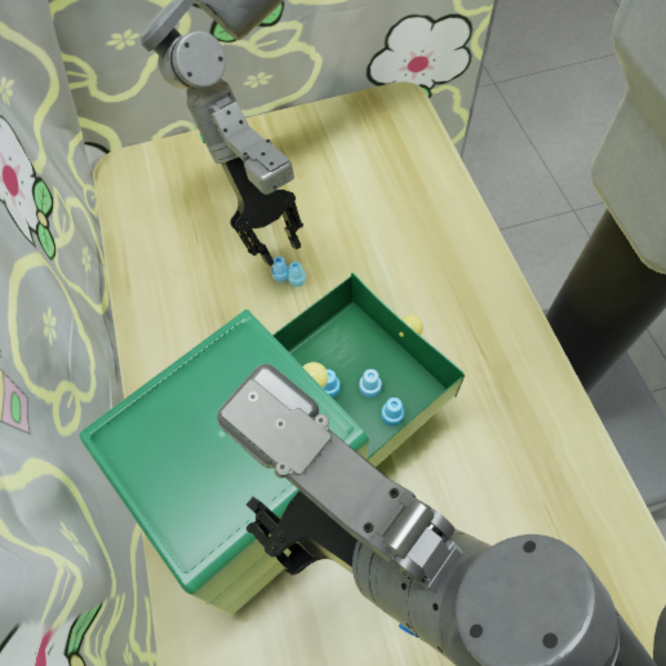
Could you work out the distance between the point at <231, 581> and the point at <618, 395>, in metres? Leave out the unit.

1.055

What distance is there between the point at <314, 213> and the point at <536, 247>, in metres? Leave out the unit.

1.067

Estimate the camera's range to the point at <231, 581>. Measure in metres. Leave out the unit.

0.586

